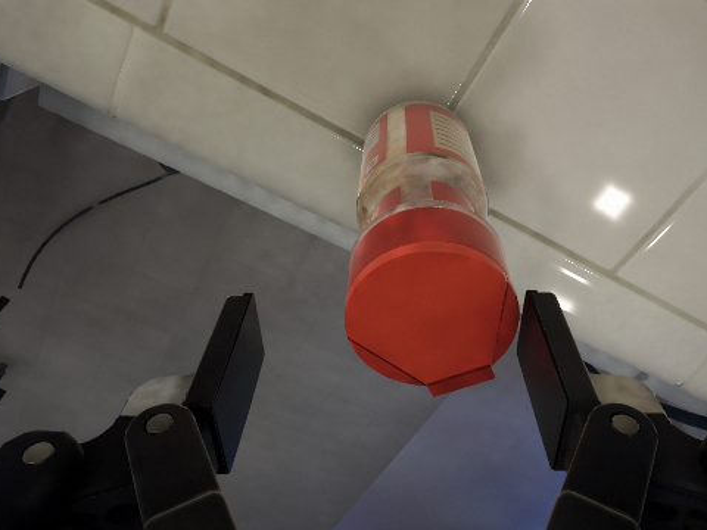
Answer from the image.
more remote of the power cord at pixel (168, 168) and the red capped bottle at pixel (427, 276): power cord
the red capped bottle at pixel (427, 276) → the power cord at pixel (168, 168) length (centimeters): 56.1
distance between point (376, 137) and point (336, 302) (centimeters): 123.4
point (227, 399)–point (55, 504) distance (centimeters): 3.4
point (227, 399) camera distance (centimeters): 11.8
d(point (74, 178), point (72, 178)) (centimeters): 0.3
